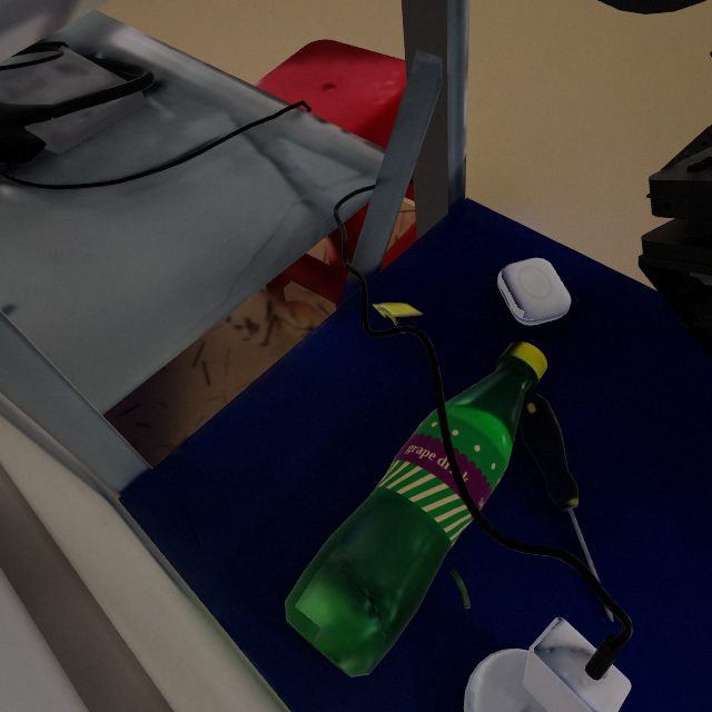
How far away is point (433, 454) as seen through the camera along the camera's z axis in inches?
14.00

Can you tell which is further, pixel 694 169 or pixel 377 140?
pixel 377 140

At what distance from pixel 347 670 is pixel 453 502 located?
10.5 cm

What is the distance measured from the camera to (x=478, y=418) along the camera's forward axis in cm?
36.9

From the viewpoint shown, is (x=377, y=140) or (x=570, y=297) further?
(x=377, y=140)

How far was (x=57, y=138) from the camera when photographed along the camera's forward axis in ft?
2.274

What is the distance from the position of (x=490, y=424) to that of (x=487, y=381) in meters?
0.040

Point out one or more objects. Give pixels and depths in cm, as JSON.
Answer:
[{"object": "white earbud case", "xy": [526, 290], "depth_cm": 46.9}, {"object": "black handled screwdriver", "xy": [556, 472], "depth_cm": 38.6}, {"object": "green plastic bottle", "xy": [404, 535], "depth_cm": 33.1}, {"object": "black cable", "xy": [596, 672], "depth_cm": 26.3}]

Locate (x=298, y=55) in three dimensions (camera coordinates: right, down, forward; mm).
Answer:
(-114, -596, 1185)

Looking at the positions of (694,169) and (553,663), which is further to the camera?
(553,663)

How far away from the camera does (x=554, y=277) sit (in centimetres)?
47.4

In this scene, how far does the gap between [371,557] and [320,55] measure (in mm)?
1105

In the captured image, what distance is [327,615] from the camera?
309 millimetres

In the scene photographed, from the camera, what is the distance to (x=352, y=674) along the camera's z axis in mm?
316

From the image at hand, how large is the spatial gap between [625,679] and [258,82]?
114.4 centimetres

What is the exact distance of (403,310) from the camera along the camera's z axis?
0.386 metres

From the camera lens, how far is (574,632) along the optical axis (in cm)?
27.9

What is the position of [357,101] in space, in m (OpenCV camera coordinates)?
(0.003, -0.452, 1.064)
